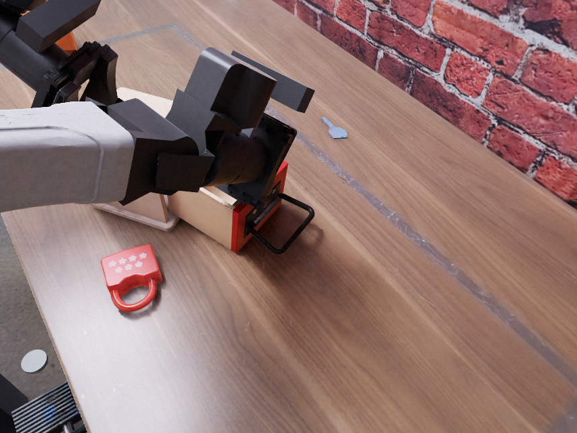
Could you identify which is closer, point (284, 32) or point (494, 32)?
point (494, 32)

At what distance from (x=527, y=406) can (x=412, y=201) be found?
320mm

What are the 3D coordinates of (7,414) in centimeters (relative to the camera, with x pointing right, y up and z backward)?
(-66.9, -47.2, -106.9)

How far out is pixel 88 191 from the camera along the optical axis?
0.308 metres

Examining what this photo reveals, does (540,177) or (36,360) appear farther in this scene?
(36,360)

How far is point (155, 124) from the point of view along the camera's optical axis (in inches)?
13.64

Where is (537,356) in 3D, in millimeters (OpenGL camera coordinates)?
(303, -170, -541)

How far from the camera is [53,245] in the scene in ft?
2.009

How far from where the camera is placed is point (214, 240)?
632 mm

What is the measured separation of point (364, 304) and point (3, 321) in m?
1.374

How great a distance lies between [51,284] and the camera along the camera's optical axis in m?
0.573

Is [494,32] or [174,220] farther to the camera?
[494,32]

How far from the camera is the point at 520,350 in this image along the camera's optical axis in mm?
546

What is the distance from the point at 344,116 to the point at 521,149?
308 millimetres

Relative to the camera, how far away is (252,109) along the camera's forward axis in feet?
1.281

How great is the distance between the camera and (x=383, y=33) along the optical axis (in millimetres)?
890

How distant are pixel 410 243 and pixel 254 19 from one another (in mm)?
711
